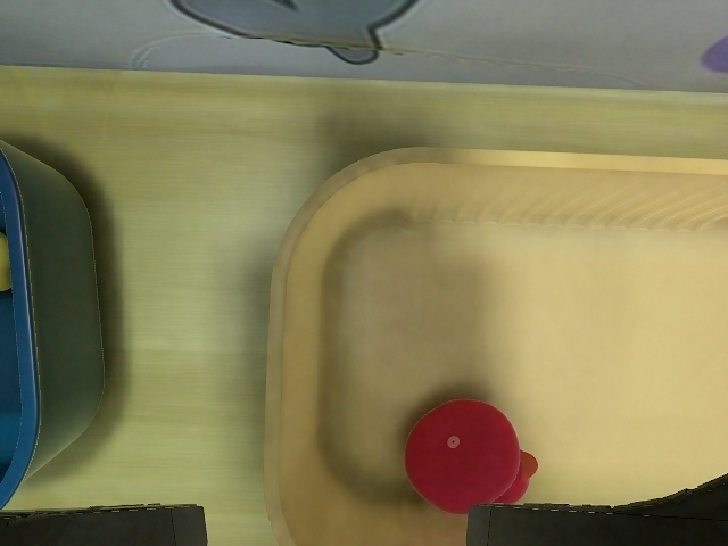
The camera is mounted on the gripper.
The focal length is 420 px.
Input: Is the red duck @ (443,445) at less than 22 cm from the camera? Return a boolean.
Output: true
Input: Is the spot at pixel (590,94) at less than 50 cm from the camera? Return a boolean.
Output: true
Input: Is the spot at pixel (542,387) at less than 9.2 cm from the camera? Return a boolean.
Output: false
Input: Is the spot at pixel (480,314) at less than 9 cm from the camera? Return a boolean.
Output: false
